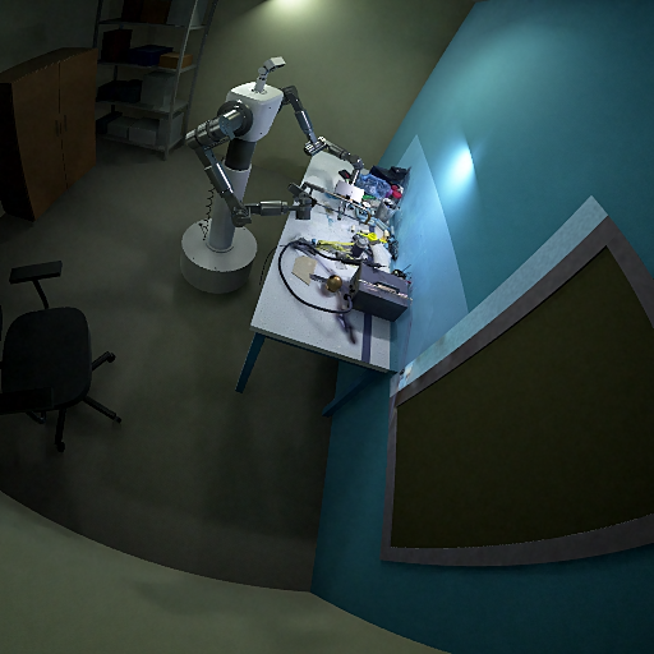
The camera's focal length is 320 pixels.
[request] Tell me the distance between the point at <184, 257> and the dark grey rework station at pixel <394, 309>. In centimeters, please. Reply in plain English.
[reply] Just about 133 centimeters.
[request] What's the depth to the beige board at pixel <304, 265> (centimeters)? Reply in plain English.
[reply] It's 147 centimeters away.
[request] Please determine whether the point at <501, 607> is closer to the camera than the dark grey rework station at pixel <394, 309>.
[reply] yes
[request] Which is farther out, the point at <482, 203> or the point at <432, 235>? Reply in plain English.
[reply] It would be the point at <432, 235>.
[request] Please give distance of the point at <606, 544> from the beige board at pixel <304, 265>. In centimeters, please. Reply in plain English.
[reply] I get 145 centimeters.
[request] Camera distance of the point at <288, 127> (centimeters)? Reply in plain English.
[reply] It's roughly 276 centimeters from the lens.
